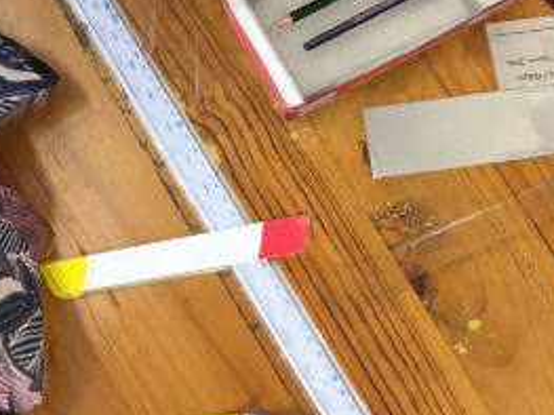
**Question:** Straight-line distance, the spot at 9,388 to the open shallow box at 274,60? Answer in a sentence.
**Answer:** The segment joining the spot at 9,388 and the open shallow box at 274,60 has a length of 27.7 cm.

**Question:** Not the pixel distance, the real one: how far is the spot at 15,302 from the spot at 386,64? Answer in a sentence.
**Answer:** In the real scene, the spot at 15,302 and the spot at 386,64 are separated by 29.2 cm, point to point.

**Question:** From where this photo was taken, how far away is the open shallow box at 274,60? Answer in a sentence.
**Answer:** Relative to the camera, the open shallow box at 274,60 sits at a depth of 110.3 cm.

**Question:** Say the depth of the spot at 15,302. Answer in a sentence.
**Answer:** In this image, the depth of the spot at 15,302 is roughly 103.8 cm.

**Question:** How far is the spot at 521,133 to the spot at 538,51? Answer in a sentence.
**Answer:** The spot at 521,133 and the spot at 538,51 are 6.1 cm apart.

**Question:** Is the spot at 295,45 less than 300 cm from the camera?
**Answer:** Yes

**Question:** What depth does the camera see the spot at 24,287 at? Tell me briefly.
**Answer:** The spot at 24,287 sits 104.1 cm from the camera.

